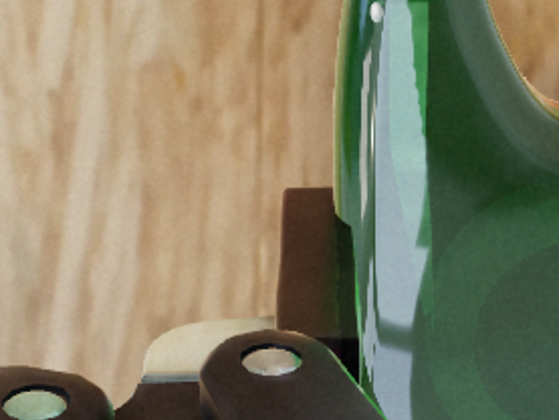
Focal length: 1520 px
Prompt: What's the camera depth reading for the point at (218,251)?
1. 0.206 metres
2. 0.047 metres
3. 0.099 metres
4. 0.023 metres
Response: 1. 0.206 metres

Prompt: What's the camera depth reading for the point at (182,154)?
1. 0.201 metres
2. 0.100 metres
Response: 1. 0.201 metres

Prompt: Distance of the point at (255,243) from the lens?
1. 0.102 metres
2. 0.206 metres
Response: 2. 0.206 metres

